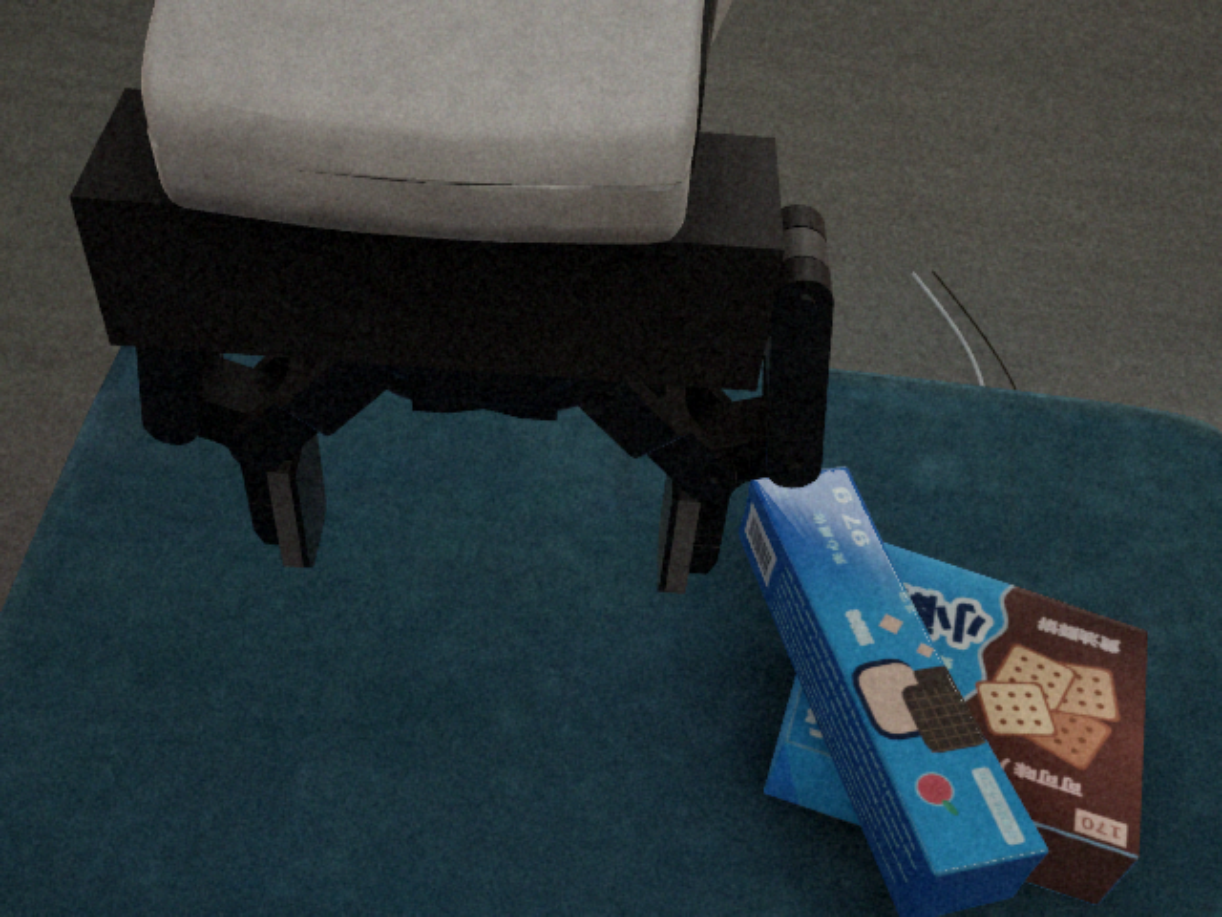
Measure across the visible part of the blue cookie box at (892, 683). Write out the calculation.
Physical size ≈ 6.3 cm
Edge pixels: (815, 717), (943, 662)
Size in the image = √((943 - 815)² + (717 - 662)²) = 139 px
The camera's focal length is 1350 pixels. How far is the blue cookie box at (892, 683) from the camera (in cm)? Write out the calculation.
Depth = focal length · physical size / size in the image = 1350 · 6.3 / 139 = 61.2 cm
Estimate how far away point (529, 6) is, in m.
0.15
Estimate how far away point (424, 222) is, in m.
0.16
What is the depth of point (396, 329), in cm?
18.4
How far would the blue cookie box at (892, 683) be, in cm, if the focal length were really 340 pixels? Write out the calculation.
Depth = focal length · physical size / size in the image = 340 · 6.3 / 139 = 15.4 cm
